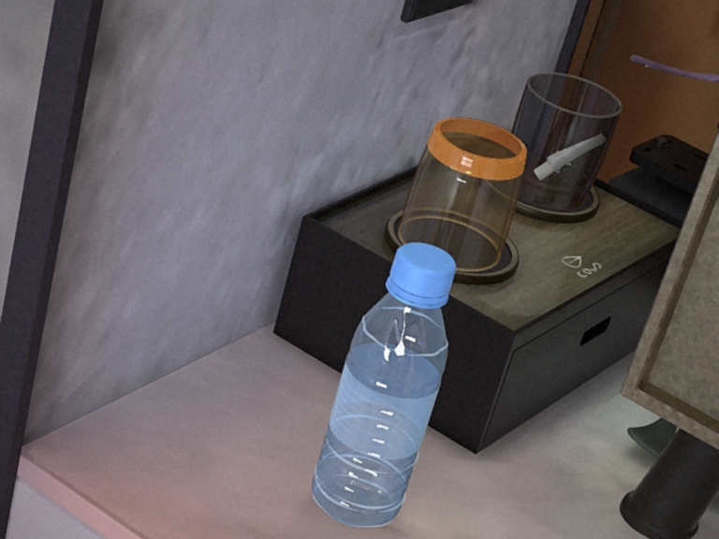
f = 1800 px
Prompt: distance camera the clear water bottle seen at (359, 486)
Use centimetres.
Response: About 104.7 centimeters.

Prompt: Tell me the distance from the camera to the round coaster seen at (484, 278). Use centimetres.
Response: About 117.6 centimeters.

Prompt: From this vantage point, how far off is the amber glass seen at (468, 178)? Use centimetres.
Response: About 115.0 centimeters.

